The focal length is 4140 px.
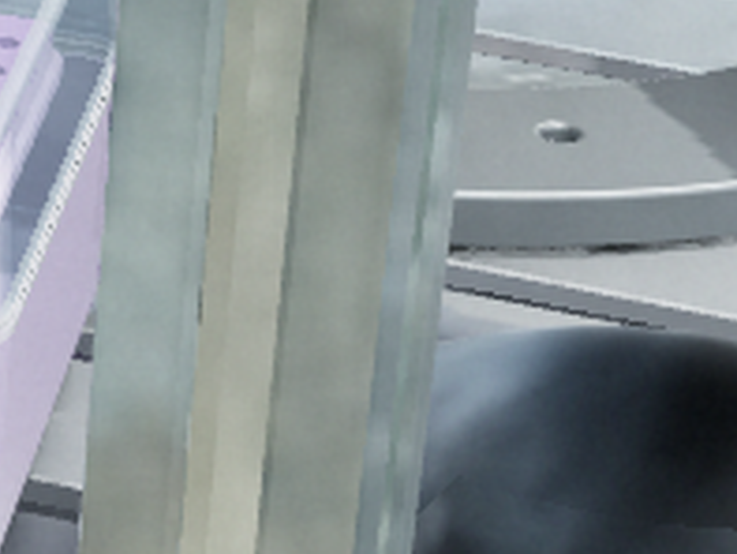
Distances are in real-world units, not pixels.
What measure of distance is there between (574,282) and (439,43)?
0.20 metres

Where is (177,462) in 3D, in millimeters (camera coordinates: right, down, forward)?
(-19, 19, 419)

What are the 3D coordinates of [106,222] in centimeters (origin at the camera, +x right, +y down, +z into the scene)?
(-2.6, -0.5, 40.9)

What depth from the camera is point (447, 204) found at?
16.74 inches

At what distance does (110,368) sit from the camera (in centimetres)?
41.6

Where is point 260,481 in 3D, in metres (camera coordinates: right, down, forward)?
(-0.011, 0.021, 0.428)

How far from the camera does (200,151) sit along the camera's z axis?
40.2 centimetres

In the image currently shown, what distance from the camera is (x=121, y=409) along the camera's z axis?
1.370ft

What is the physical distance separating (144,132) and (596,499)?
110 millimetres

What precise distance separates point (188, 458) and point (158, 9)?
0.05 metres

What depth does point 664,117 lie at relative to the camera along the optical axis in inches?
24.83

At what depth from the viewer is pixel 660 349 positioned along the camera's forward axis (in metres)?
0.51

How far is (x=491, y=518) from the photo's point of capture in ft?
1.62

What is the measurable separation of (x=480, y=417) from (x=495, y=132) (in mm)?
125

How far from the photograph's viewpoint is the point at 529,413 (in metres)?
0.50

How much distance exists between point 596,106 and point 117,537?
22.2cm

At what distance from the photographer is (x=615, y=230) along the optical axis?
0.61 meters
